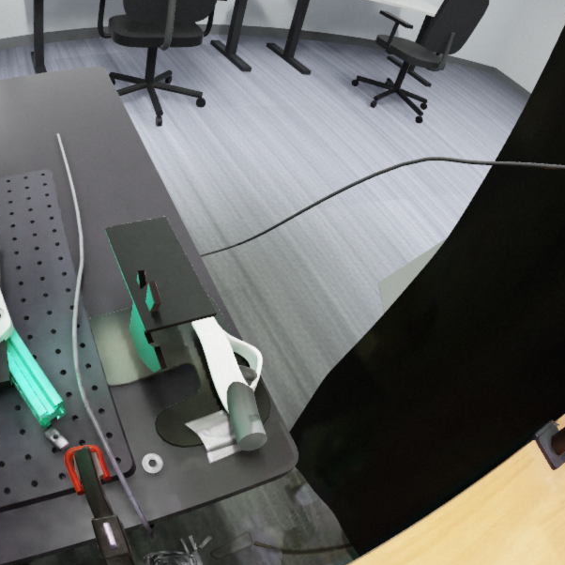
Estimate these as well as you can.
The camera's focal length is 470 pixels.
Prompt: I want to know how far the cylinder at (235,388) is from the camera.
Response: around 41.3 centimeters

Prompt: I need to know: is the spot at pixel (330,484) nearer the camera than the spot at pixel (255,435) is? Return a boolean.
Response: false

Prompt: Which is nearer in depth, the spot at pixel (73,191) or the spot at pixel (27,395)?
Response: the spot at pixel (27,395)

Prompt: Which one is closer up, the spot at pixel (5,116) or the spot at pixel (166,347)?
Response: the spot at pixel (166,347)

